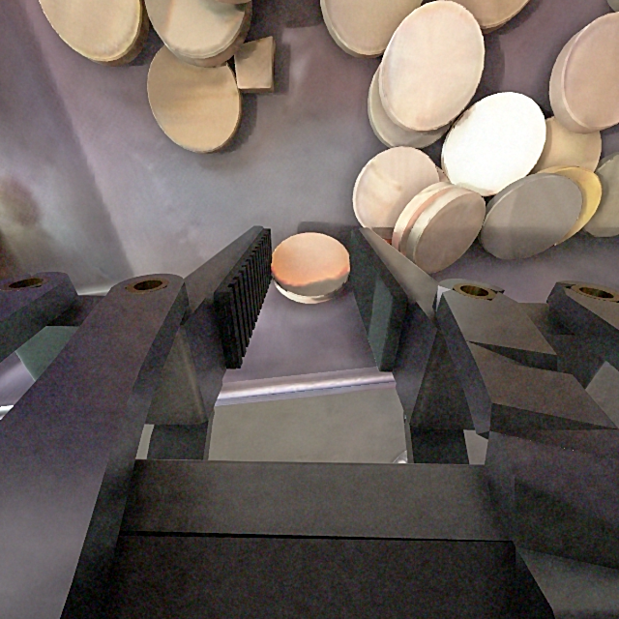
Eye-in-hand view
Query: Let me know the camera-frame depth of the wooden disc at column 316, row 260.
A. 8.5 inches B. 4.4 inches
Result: B
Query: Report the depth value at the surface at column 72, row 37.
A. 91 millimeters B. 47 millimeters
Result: A
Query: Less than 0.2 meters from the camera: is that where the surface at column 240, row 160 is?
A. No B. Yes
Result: B
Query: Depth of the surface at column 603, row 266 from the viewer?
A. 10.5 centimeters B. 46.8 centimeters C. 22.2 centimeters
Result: A
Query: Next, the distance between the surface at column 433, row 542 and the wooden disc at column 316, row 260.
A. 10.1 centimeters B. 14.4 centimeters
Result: A
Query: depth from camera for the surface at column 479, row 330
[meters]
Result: 0.031 meters
